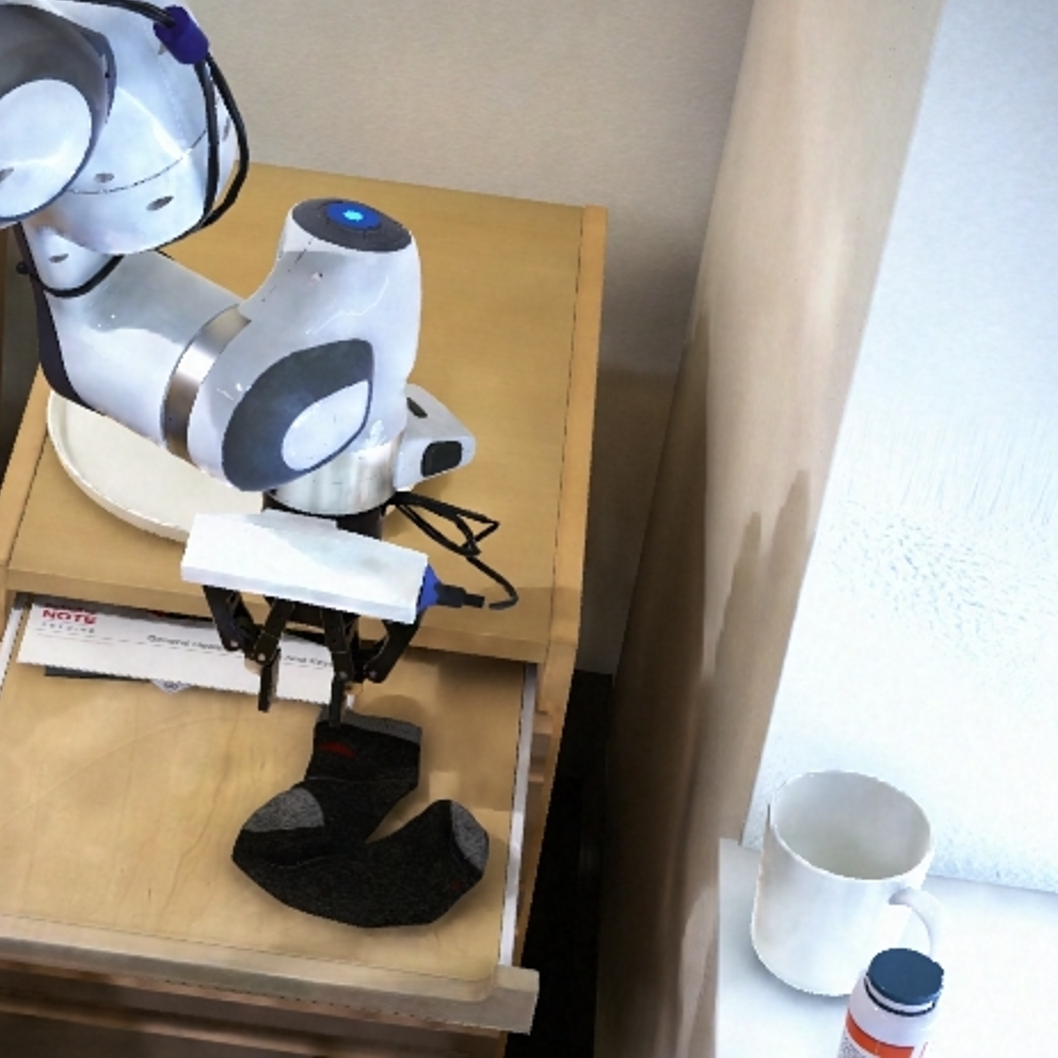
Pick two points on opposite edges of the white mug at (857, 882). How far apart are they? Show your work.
Real size ≈ 9.0 cm
Opposite edges: (759, 882), (923, 882)
Apparent size = 923 − 759 = 164 px
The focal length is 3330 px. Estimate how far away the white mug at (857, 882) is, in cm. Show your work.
Depth = focal length × real size ÷ apparent size = 3330 × 9.0 ÷ 164 = 182.7 cm
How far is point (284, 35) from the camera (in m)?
2.744
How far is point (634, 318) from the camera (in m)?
2.871
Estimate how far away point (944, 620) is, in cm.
183.7
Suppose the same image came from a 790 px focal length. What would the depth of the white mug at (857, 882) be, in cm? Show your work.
Depth = focal length × real size ÷ apparent size = 790 × 9.0 ÷ 164 = 43.4 cm
